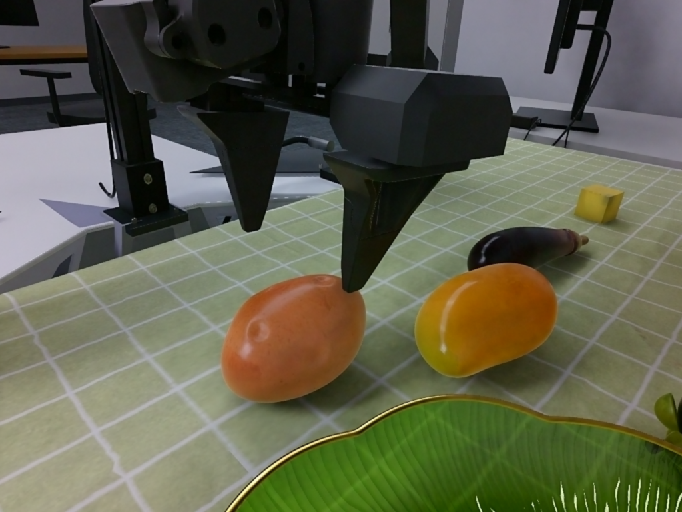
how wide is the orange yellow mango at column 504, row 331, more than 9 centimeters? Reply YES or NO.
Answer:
NO
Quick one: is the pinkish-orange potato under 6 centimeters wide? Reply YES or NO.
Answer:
NO
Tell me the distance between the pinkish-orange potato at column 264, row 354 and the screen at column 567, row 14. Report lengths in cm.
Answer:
92 centimeters
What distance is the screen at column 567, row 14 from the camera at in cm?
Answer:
85 centimeters
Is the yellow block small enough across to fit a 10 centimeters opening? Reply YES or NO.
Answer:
YES
